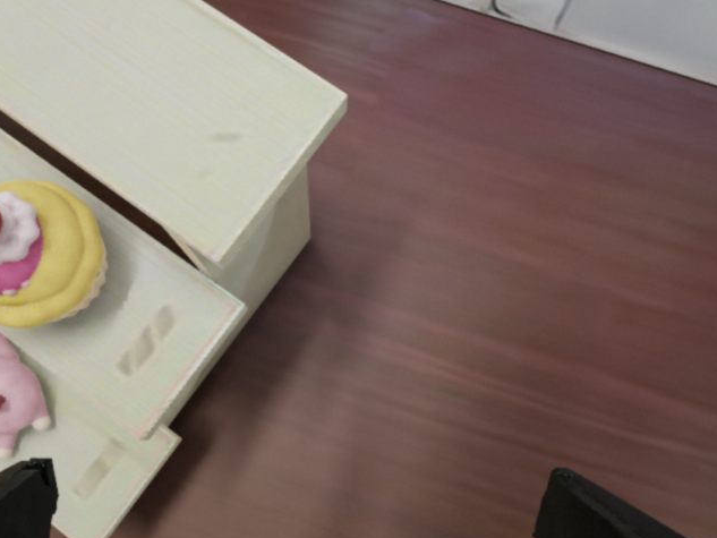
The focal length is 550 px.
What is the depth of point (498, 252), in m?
0.335
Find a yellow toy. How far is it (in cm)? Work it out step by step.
Position in the image: (28, 236)
Endpoints: (0, 183), (44, 323)
Size in pixels = √((44 - 0)² + (323 - 183)²) = 147 px
Actual size ≈ 5.0 cm
Distance from the camera = focal length × actual size / size in pixels = 550 × 5.0 / 147 = 18.7 cm
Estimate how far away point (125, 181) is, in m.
0.165
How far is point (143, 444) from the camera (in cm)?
26.6
